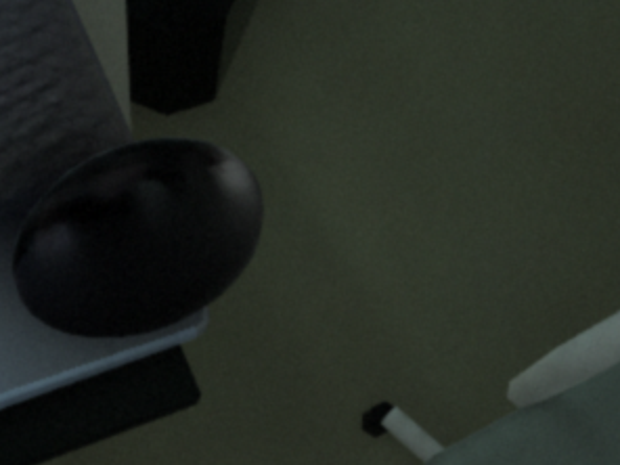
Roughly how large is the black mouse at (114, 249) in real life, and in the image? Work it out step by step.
Actual span ~ 9.5 cm
Endpoints: (19, 297), (257, 178)
Span in the image = sqrt((257 - 19)**2 + (297 - 178)**2) = 266 px
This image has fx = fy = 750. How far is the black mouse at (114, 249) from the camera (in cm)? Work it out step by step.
Distance from the camera = focal length * actual span / span in the image = 750 * 9.5 / 266 = 26.8 cm
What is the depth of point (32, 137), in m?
0.291
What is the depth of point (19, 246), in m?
0.256
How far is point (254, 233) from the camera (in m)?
0.278
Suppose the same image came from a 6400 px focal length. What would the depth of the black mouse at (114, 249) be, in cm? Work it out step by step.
Distance from the camera = focal length * actual span / span in the image = 6400 * 9.5 / 266 = 228.6 cm
